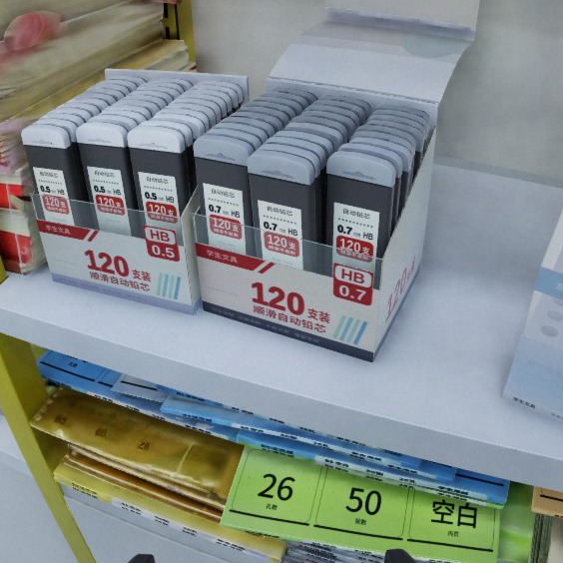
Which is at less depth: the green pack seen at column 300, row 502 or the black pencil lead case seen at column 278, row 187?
Between the black pencil lead case seen at column 278, row 187 and the green pack seen at column 300, row 502, the nearer to the camera turns out to be the black pencil lead case.

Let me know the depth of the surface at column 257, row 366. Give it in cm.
From the viewpoint of this photo, the surface at column 257, row 366 is 33.8 cm away.

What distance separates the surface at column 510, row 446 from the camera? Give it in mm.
The surface at column 510, row 446 is at a depth of 288 mm.

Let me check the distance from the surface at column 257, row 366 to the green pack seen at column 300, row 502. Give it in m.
The estimated distance from the green pack seen at column 300, row 502 to the surface at column 257, row 366 is 0.117 m.

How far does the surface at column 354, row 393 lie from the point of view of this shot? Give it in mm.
Measured from the camera, the surface at column 354, row 393 is 321 mm away.

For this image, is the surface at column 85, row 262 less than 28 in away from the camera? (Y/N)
Y

